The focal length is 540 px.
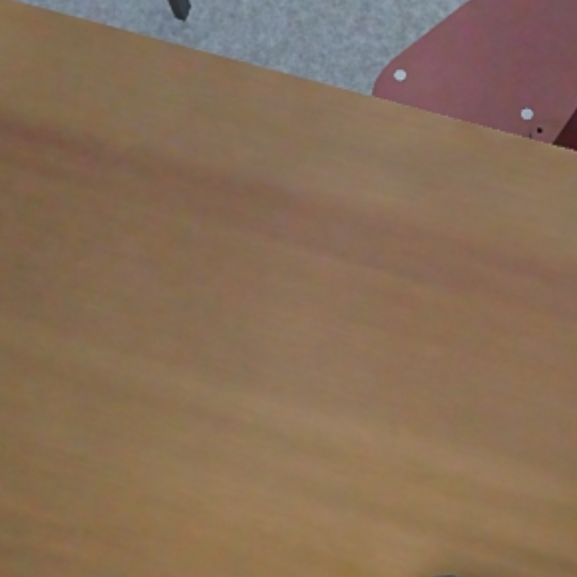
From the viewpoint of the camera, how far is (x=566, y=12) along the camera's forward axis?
617 mm

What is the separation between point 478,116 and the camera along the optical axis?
0.59 m

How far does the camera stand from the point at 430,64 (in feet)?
2.03

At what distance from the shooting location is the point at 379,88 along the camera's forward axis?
2.023 ft

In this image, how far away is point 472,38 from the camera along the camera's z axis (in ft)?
2.04

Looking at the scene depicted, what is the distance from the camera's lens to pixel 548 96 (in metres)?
0.59

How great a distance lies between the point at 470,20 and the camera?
0.63 m
